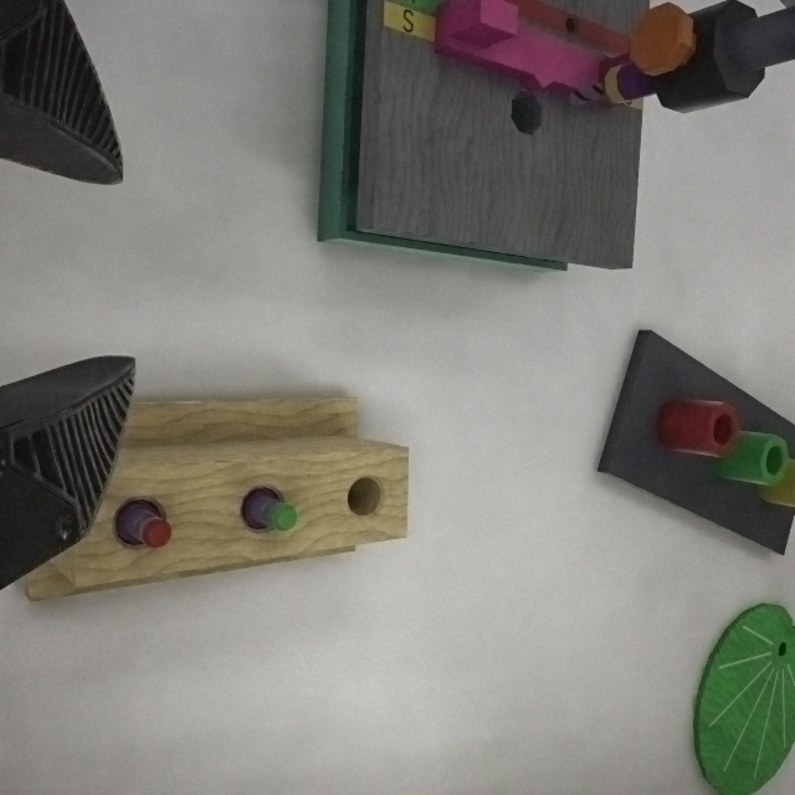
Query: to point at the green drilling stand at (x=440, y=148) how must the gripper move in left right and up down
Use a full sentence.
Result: Relative to where the gripper currently aims, the green drilling stand at (x=440, y=148) lies 68 millimetres to the right and 53 millimetres up.
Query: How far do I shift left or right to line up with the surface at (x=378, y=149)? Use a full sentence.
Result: Laterally, the surface at (x=378, y=149) lies away from the gripper tips by 44 millimetres to the right.
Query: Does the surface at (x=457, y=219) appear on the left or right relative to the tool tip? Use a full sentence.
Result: For alignment with the surface at (x=457, y=219), the direction of travel is right.
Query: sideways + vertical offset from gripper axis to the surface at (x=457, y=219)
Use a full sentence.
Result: The alignment correction needed for the surface at (x=457, y=219) in the gripper's own frame is 76 millimetres to the right and 23 millimetres up.
